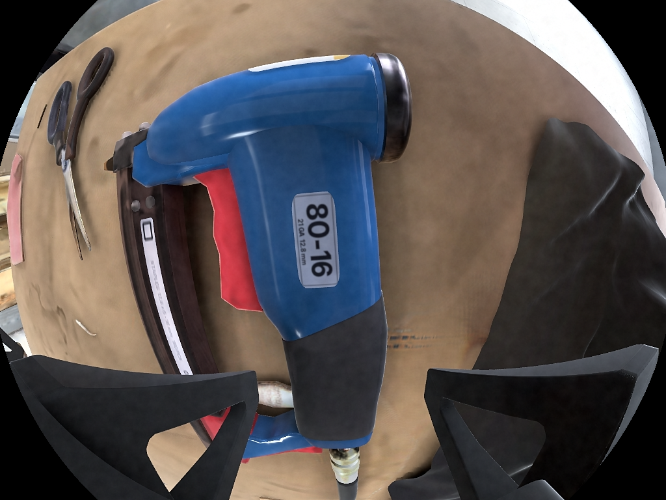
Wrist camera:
Between point (164,434) and point (265,210), the one that lies farther from the camera is point (164,434).
The camera is separated from the scissors at (73,201) by 3.6 inches.
Point (555,282) has a depth from the camera of 4.1 inches.
